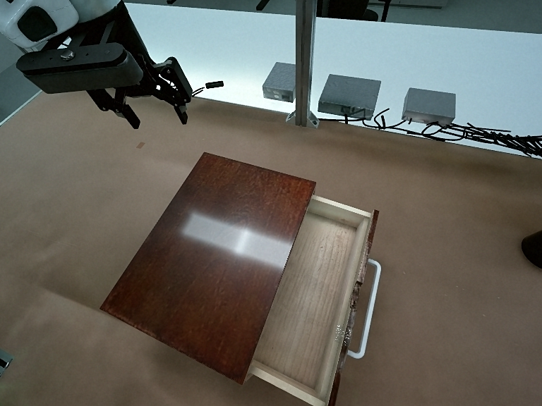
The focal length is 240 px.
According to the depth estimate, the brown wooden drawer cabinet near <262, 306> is 14.2 in from the camera.
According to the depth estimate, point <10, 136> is 37.1 in from the camera.
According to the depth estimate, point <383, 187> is 26.8 in from the camera.
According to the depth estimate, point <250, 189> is 18.4 in from the camera.
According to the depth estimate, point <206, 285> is 15.1 in from the camera.
